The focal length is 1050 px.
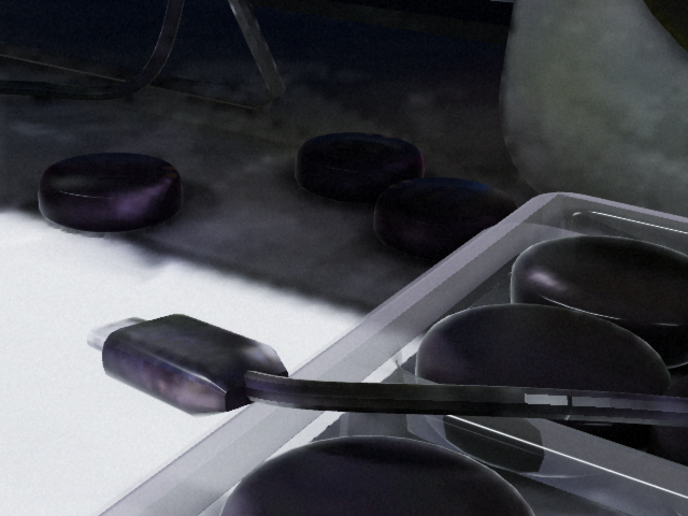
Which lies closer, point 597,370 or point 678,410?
point 678,410

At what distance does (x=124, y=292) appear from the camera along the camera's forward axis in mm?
200

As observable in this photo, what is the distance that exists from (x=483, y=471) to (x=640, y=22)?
14.6cm

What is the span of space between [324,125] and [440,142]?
0.035 m

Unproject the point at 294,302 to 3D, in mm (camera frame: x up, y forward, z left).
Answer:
(-8, 199, 9)

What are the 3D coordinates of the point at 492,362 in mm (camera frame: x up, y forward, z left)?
(-13, 130, -18)

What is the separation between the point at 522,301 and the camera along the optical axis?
0.153m

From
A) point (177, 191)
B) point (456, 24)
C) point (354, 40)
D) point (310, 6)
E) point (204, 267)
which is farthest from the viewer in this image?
point (310, 6)

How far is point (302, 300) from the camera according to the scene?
0.200m

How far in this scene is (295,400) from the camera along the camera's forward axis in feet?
0.358

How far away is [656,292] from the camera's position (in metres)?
0.150

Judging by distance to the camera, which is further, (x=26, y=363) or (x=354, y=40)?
(x=354, y=40)

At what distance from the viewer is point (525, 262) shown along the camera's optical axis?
0.159 metres

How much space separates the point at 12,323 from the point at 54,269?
2.3cm

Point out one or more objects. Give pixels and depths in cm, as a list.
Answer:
- black cord [47,89]: 31.7 cm
- black cable plug [206,383]: 11.2 cm

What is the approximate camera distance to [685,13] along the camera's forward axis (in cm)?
21.3

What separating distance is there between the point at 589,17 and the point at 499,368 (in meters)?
0.131

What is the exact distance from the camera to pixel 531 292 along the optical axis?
0.151 m
